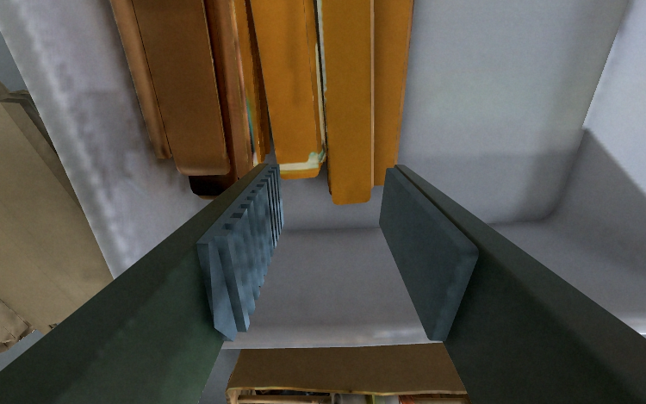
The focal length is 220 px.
The point at column 38, row 6 sits 7 cm from the camera.
Subtracting the depth of the long orange-brown bar seen at column 170, row 114 from that of the point at column 297, row 253 gives 7 cm.
In this image, the point at column 593, row 289 is behind the point at column 220, row 65 by roughly 3 cm.
In terms of distance to the camera, between the point at column 185, row 12 and the point at column 362, row 128 the larger belongs to the point at column 362, row 128.
The distance between the lens and the point at column 487, row 103 is 15 cm.
